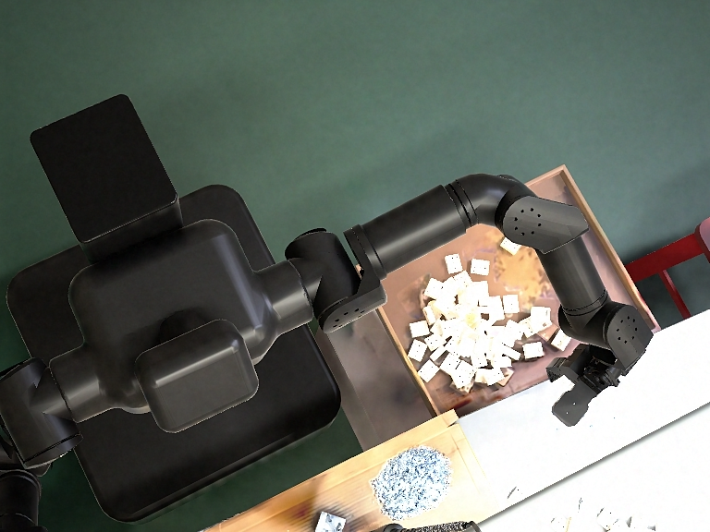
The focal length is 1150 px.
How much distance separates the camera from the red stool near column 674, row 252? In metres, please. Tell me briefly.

That's 2.75 m.

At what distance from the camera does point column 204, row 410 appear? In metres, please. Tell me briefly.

That's 1.55 m.

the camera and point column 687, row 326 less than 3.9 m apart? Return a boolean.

true

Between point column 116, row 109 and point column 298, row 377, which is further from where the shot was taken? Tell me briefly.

My answer is point column 298, row 377.

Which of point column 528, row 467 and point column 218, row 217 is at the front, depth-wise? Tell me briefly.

Point column 528, row 467 is the nearer one.

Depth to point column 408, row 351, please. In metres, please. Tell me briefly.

2.30 m, roughly.

